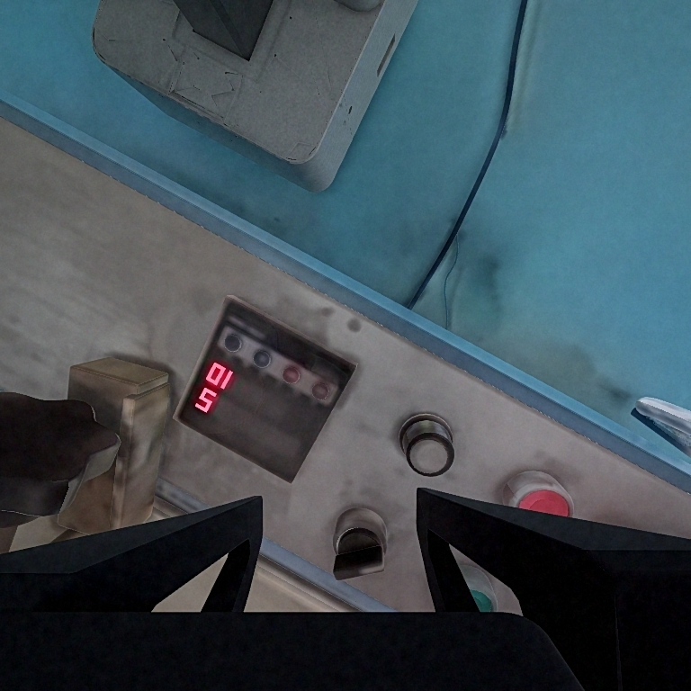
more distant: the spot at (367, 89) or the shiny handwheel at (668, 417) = the spot at (367, 89)
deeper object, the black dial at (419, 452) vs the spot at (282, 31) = the spot at (282, 31)
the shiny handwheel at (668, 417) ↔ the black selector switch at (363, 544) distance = 292 mm
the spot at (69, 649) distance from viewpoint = 29 mm
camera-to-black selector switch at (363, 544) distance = 166 mm
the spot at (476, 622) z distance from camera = 31 mm
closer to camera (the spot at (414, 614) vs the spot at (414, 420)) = the spot at (414, 614)
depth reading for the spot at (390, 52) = 721 mm
